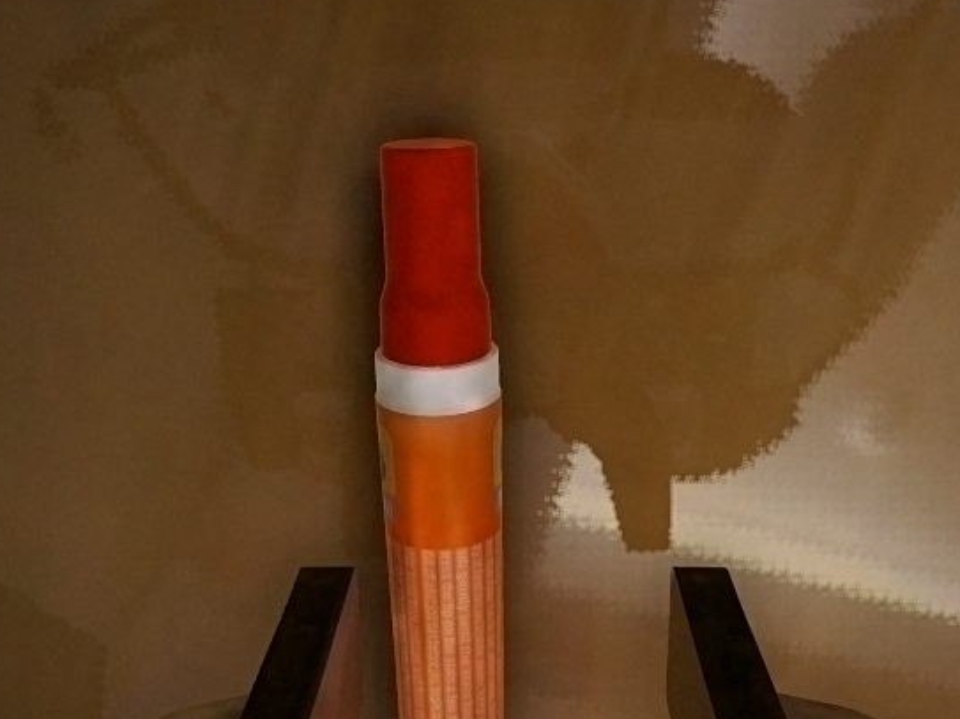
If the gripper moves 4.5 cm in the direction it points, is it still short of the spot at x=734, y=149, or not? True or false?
false
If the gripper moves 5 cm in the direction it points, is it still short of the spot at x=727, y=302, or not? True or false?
false
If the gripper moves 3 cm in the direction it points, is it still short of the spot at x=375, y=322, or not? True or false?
false
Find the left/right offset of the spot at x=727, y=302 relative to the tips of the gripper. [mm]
30 mm right
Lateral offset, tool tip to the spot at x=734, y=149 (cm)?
3.0 cm right
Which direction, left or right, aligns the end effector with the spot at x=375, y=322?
left
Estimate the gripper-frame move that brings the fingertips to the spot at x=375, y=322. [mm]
20 mm left, 38 mm up, 17 mm forward
